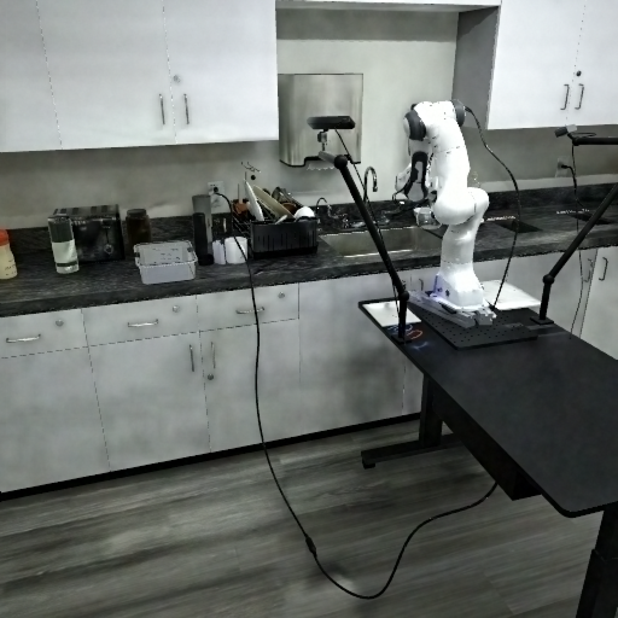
Which is the far one, the surface at (501,372) or the clear plastic box at pixel (170,260)?
=> The clear plastic box at pixel (170,260)
Could you estimate how far the wall cupboard door at pixel (205,58) is from the camera? No need to be exact.
=> 2.1 m
Which one is less deep in the scene, the surface at (330,464) or the kitchen drawer at pixel (100,331)?
=> The kitchen drawer at pixel (100,331)
Let me know whether the base cabinet door at pixel (139,431) is farther from the camera than 5 m. Write 1 for yes and 0 for no.
=> 0
